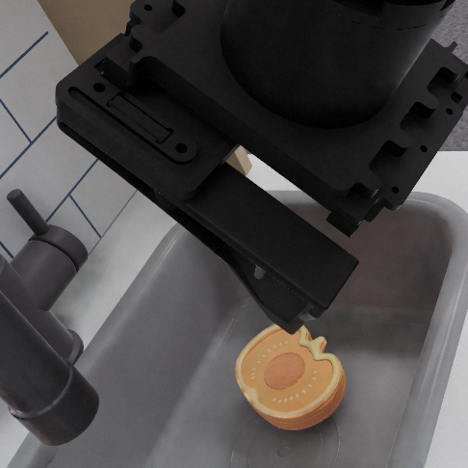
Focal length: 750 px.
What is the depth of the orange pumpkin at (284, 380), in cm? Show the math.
Actual size ≈ 4.4 cm
Endpoints: (250, 403), (326, 353)
Apparent size = √((326 - 250)² + (403 - 353)²) = 91 px
Depth = focal length × actual size / apparent size = 750 × 4.4 / 91 = 36.3 cm
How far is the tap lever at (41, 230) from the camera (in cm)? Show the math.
Actual size ≈ 4.8 cm
Endpoints: (8, 202), (83, 265)
Apparent size = √((83 - 8)² + (265 - 202)²) = 98 px
Depth = focal length × actual size / apparent size = 750 × 4.8 / 98 = 36.7 cm
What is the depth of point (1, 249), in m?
0.383
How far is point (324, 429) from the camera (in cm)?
37.5
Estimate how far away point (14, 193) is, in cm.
35.6
